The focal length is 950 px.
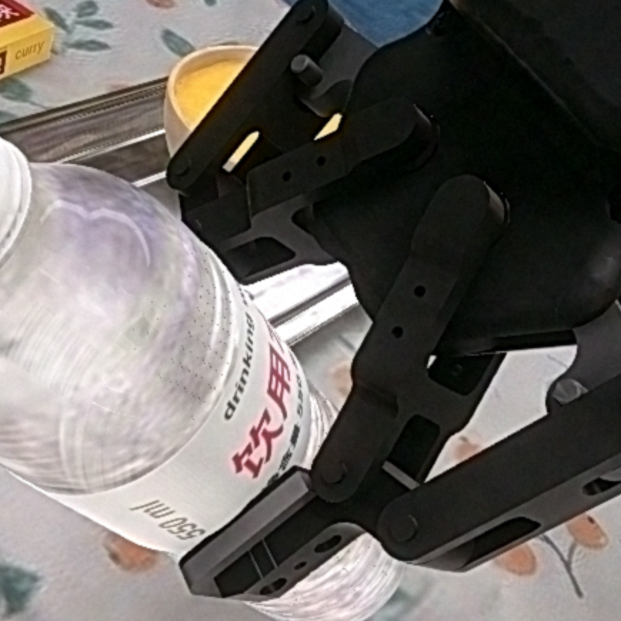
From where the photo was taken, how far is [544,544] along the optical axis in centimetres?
40.1

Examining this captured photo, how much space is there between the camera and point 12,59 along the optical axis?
0.51 meters

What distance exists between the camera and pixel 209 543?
0.659ft

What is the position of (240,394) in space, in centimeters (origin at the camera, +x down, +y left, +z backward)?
(1.6, 1.4, -18.0)

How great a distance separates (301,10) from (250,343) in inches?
3.64

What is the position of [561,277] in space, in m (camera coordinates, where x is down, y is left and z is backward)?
(-0.006, -0.046, -0.179)

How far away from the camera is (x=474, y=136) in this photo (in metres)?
0.20

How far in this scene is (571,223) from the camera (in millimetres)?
181

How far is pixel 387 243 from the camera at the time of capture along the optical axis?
201mm

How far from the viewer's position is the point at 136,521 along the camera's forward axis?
0.618 ft

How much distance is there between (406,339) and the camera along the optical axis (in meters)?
0.18

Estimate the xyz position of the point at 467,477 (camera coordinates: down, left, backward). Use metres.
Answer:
(0.030, -0.028, -0.175)

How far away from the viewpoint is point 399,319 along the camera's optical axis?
0.19 m
